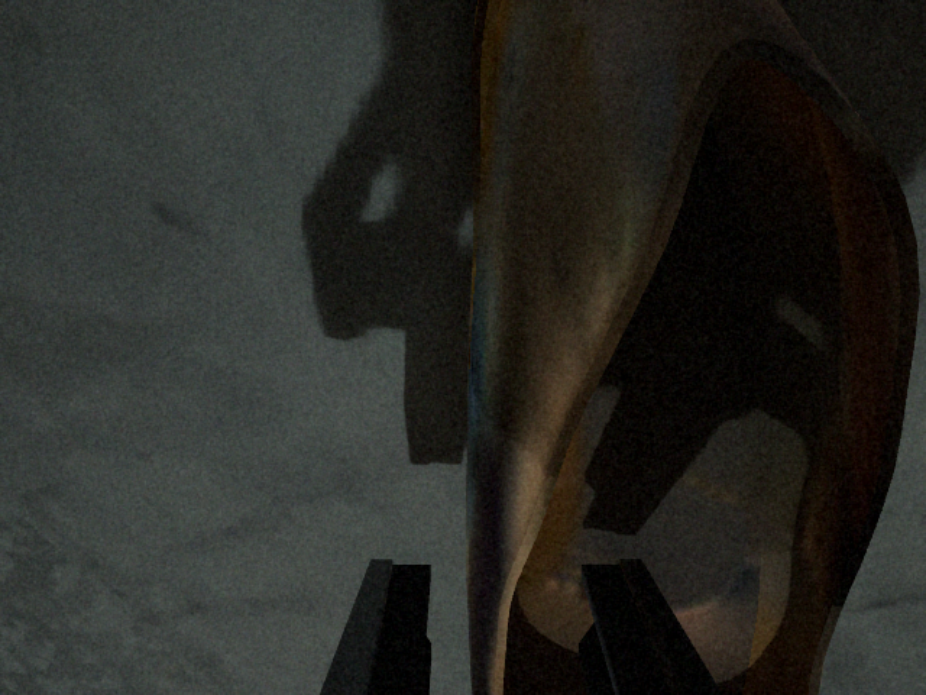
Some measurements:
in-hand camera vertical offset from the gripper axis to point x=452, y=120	9 centimetres up
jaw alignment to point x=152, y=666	11 centimetres left, 8 centimetres down
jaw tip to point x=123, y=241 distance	11 centimetres
